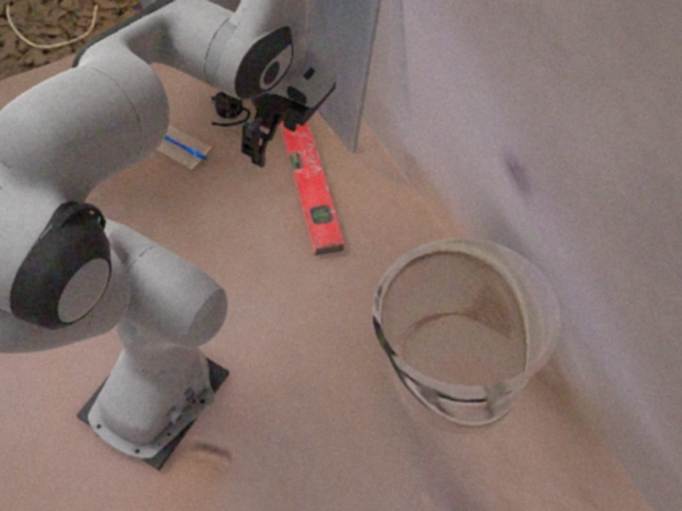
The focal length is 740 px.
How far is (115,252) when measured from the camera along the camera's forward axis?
91.8cm

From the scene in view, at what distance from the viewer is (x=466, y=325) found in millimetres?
1382

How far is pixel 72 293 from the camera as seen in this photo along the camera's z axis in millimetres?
646

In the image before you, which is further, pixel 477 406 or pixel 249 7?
pixel 477 406

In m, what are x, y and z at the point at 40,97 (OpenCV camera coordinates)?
(-0.268, -0.141, 0.656)

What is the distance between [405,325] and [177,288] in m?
0.535

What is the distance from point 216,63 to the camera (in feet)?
2.957

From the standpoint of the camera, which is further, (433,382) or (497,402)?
(497,402)

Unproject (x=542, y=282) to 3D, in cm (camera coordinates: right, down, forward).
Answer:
(33.0, 4.5, 121.3)

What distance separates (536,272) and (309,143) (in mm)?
590

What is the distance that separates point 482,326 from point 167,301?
0.657 metres

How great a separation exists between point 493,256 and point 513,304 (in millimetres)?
100

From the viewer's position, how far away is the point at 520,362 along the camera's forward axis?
132.6 cm

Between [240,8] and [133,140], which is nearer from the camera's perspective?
[133,140]

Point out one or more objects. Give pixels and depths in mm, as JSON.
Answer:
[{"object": "red spirit level", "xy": [327, 236], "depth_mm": 1456}, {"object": "beige rectangular slab", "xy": [183, 156], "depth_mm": 1552}, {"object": "clear bucket", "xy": [440, 301], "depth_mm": 1373}]

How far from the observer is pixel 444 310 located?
1393mm

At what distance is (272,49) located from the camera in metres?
0.908

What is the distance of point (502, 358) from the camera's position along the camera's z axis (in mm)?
1333
